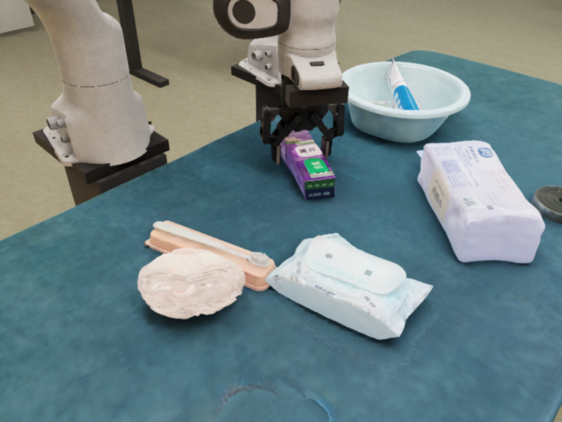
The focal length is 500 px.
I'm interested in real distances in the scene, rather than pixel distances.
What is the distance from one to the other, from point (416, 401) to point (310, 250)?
21.9cm

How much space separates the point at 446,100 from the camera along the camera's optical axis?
3.453 feet

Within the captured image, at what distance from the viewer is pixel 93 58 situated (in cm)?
78.0

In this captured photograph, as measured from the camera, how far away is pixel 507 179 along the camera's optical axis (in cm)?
75.5

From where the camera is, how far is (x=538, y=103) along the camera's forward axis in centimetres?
114.6

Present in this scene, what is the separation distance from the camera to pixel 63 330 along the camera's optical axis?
0.608m

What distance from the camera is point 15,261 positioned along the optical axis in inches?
27.69

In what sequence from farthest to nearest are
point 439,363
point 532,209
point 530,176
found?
1. point 530,176
2. point 532,209
3. point 439,363

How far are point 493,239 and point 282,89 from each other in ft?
1.261

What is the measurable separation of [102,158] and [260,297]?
410 millimetres

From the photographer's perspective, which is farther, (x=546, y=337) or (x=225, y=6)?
(x=225, y=6)

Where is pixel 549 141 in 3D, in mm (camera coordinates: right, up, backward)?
(540, 140, -1005)

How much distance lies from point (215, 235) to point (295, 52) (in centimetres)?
29.4

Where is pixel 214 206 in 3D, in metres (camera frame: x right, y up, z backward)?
(-0.108, 0.008, -0.814)

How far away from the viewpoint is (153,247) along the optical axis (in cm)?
72.3

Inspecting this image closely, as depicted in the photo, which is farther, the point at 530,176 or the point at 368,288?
the point at 530,176

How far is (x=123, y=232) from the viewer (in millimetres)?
757
